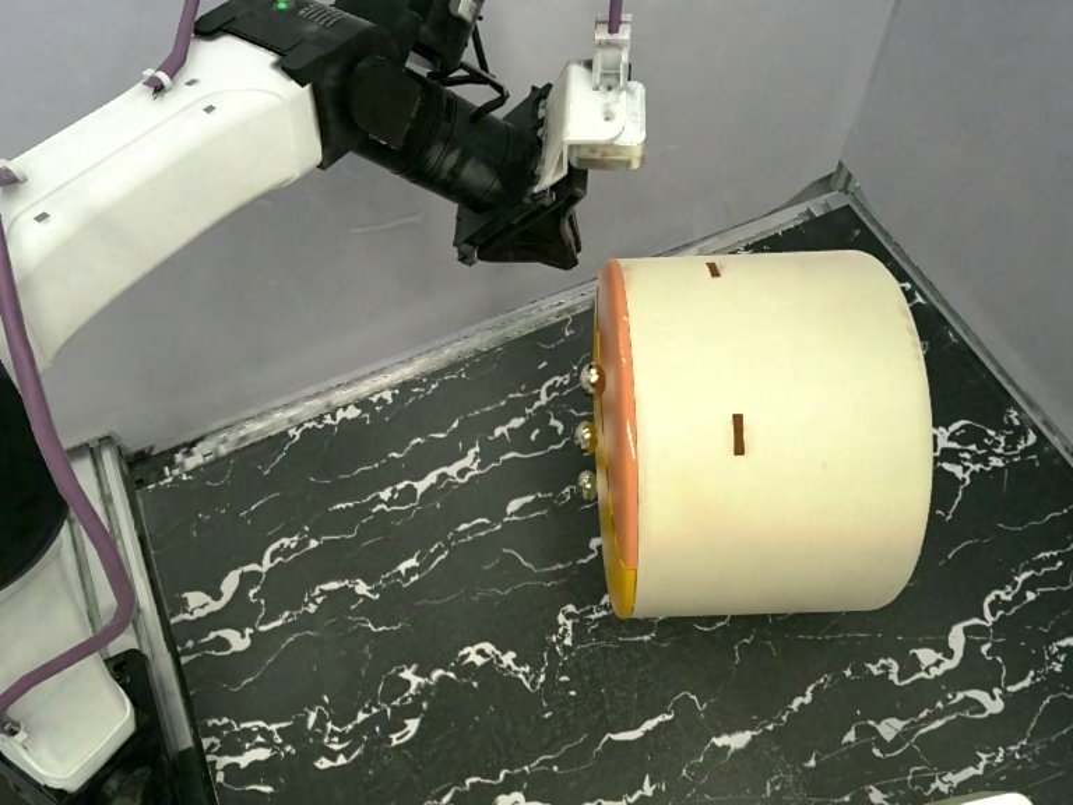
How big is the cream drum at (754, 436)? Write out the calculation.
Actual span ≈ 21.9 cm
Opposite edges: (748, 254), (760, 613)
Span in the image = √((760 - 748)² + (613 - 254)²) = 359 px
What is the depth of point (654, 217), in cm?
88.8
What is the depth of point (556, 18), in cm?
66.1
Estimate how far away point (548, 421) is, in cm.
78.8
